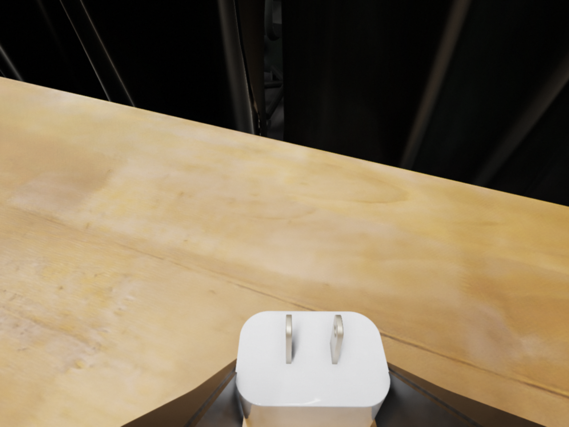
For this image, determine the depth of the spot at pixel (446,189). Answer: Around 9.9 inches
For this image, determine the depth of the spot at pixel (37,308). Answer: Around 6.9 inches
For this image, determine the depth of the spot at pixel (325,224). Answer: Around 8.8 inches
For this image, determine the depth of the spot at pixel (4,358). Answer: Around 6.2 inches
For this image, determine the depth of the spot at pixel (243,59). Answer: Around 9.2 inches
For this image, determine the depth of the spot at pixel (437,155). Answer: Around 13.0 inches
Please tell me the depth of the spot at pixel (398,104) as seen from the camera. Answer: Around 9.3 inches
